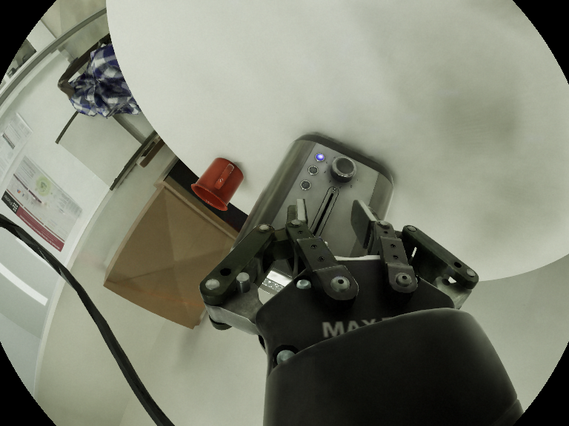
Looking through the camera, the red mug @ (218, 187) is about 0.391 metres away.
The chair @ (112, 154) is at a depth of 0.853 metres.
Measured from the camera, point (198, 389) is 0.726 metres away.
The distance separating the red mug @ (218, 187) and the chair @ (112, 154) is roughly 0.948 metres.
